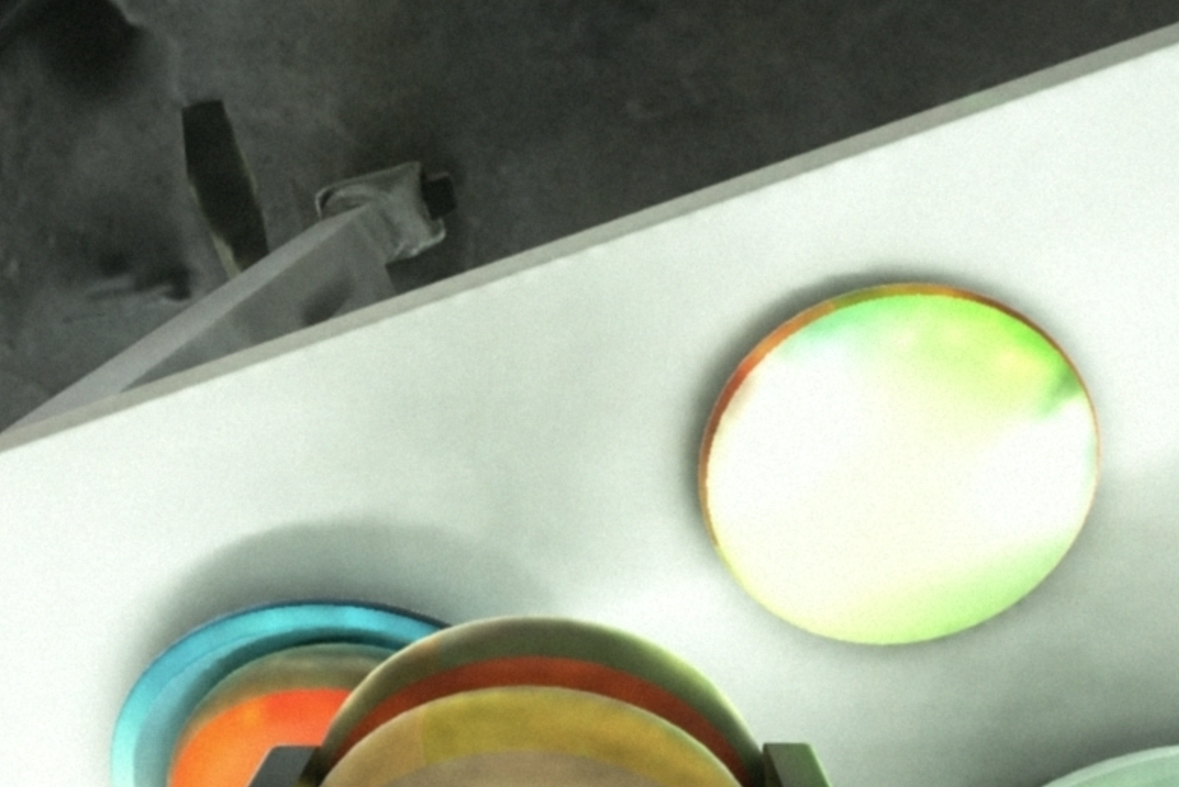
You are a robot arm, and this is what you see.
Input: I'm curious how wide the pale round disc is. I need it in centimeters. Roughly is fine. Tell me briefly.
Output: About 7 cm.
